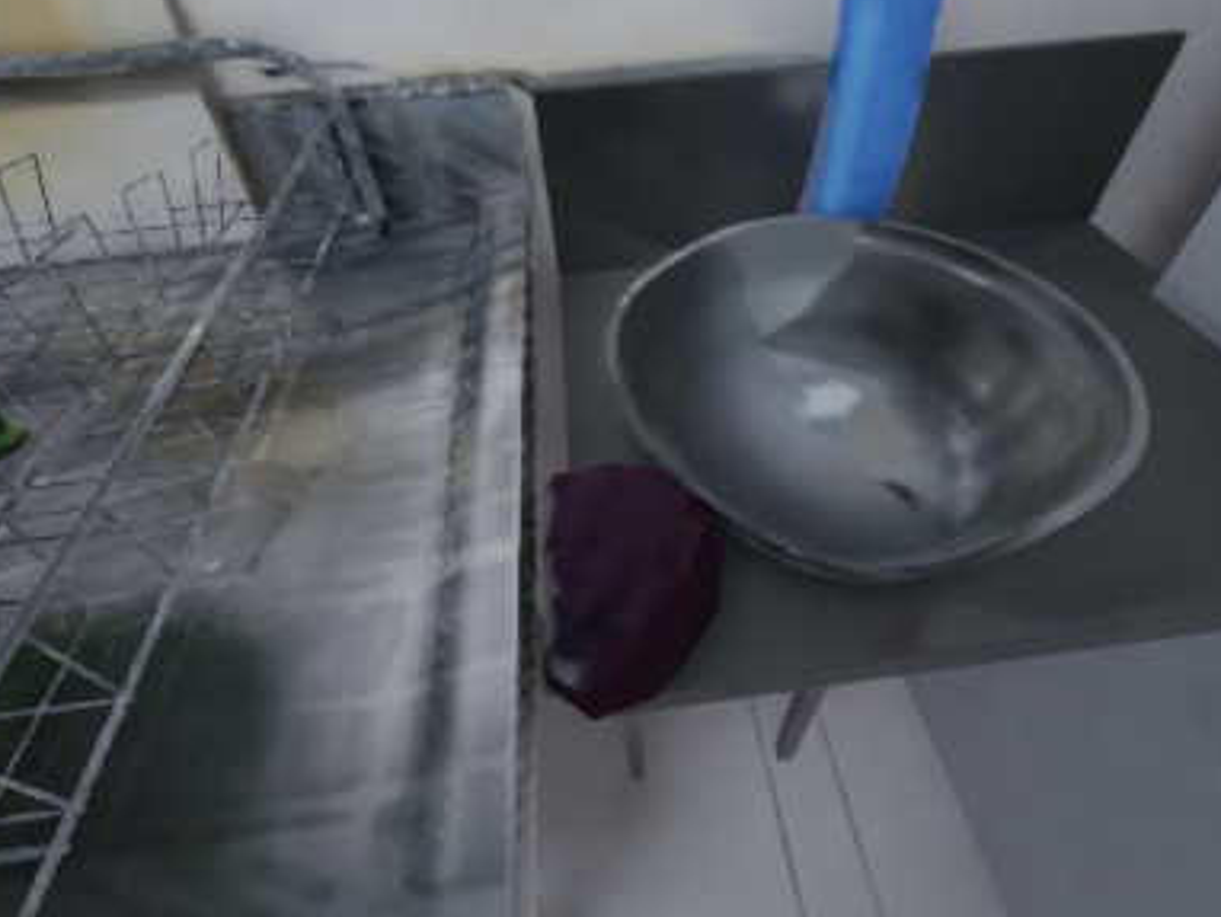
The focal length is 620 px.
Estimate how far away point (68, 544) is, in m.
0.18
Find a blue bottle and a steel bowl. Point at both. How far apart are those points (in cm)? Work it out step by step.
Blue bottle: at (867, 59), depth ≈ 38.3 cm
Steel bowl: at (781, 410), depth ≈ 43.1 cm
Offset across the image ≈ 22.3 cm
Depth offset = 43.1 − 38.3 = 4.8 cm
Total distance = √(offset across the image² + depth offset²) = √(22.3² + 4.8²) = 22.8 cm
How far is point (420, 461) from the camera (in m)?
0.32
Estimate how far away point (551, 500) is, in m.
0.29
